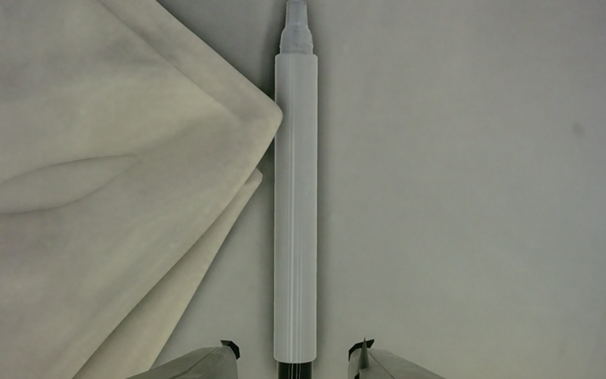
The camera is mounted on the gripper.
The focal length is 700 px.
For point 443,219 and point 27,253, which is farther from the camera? Point 443,219.
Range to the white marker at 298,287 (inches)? Approx. 5.9in.
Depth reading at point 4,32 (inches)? Approx. 5.5in.
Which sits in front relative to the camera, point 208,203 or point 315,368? Point 208,203.
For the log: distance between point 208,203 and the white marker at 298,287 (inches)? Approx. 1.1in.
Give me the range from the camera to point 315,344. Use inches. Approx. 6.0in.
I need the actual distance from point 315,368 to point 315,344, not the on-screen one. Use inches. Approx. 0.4in.
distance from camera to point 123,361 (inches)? Approx. 5.9in.
